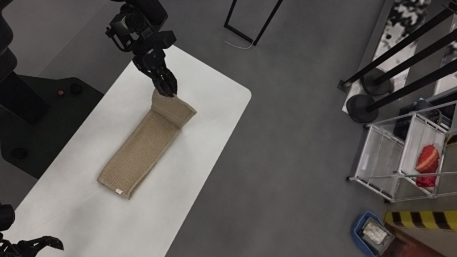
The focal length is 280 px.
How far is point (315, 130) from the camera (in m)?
2.429
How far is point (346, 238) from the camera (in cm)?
222.0
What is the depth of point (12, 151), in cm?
154.9
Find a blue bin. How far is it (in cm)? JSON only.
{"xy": [356, 240], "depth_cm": 219.7}
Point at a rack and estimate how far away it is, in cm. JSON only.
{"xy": [418, 138], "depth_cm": 206.5}
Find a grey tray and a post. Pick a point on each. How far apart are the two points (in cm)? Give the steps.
Grey tray: at (360, 233), depth ≈ 221.1 cm
Post: at (428, 78), depth ≈ 198.5 cm
Difference in the image plane ≈ 122.3 cm
Depth difference = 221.1 − 198.5 = 22.6 cm
Straight-line distance = √(difference in the image plane² + depth difference²) = √(122.3² + 22.6²) = 124.4 cm
